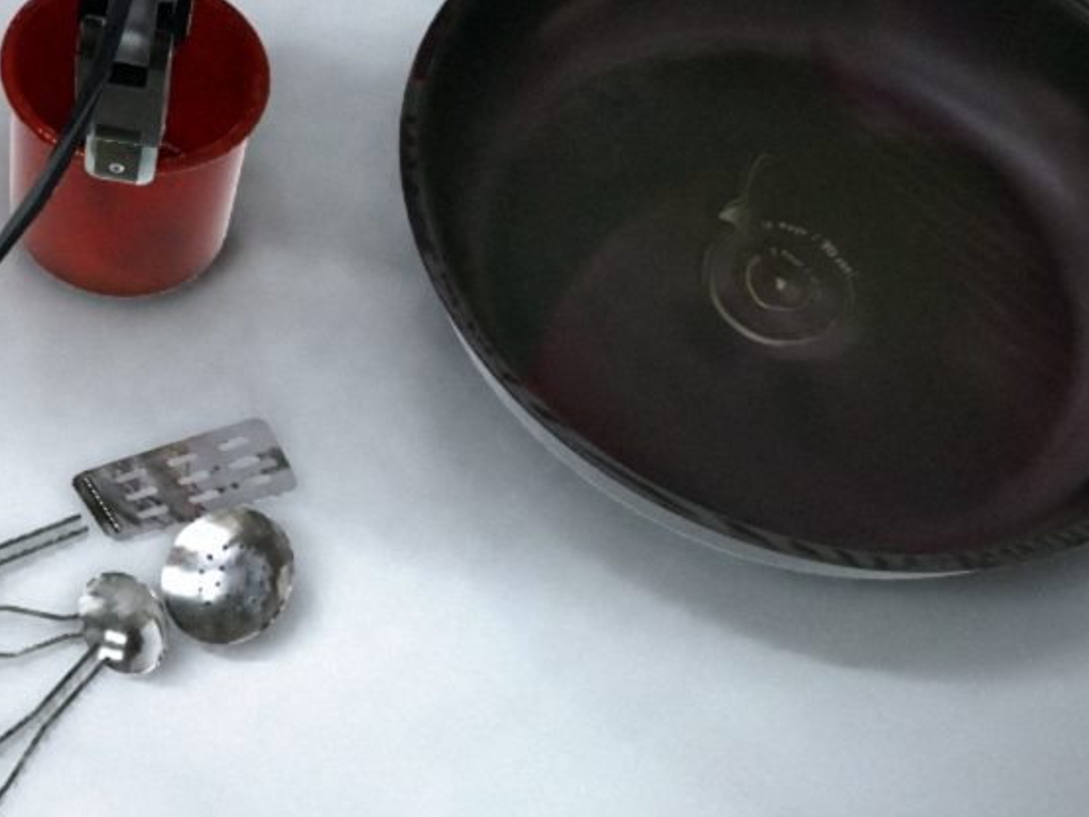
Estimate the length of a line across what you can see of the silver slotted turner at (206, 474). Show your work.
Actual size ≈ 7.2 cm
Edges: (88, 511), (283, 451)
Apparent size = √((283 - 88)² + (511 - 451)²) = 204 px
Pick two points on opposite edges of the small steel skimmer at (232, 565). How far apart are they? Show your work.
Actual size ≈ 4.6 cm
Edges: (196, 639), (259, 512)
Apparent size = √((259 - 196)² + (639 - 512)²) = 142 px
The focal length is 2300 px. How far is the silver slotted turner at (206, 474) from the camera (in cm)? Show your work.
Depth = focal length · actual size / apparent size = 2300 · 7.2 / 204 = 81.2 cm
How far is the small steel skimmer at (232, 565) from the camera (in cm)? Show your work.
Depth = focal length · actual size / apparent size = 2300 · 4.6 / 142 = 74.5 cm
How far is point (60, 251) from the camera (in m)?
0.804
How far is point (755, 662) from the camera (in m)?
0.776
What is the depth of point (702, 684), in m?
0.768
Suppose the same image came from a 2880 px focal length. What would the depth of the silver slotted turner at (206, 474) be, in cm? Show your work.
Depth = focal length · actual size / apparent size = 2880 · 7.2 / 204 = 101.6 cm
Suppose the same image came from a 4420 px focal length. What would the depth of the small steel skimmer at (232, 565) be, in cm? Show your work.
Depth = focal length · actual size / apparent size = 4420 · 4.6 / 142 = 143.2 cm
